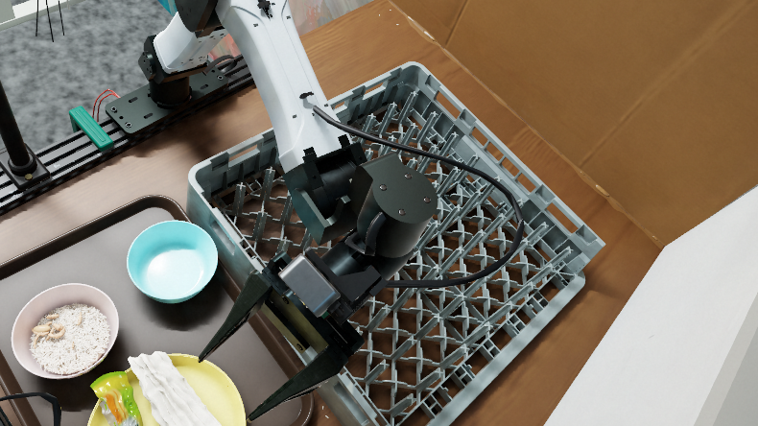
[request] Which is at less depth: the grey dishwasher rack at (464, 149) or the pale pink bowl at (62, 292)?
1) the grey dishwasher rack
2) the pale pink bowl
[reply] 2
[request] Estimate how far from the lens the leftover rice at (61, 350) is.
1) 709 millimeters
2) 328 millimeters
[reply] 1
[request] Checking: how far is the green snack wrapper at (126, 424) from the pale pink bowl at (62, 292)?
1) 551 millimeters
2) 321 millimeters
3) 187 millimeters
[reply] 3
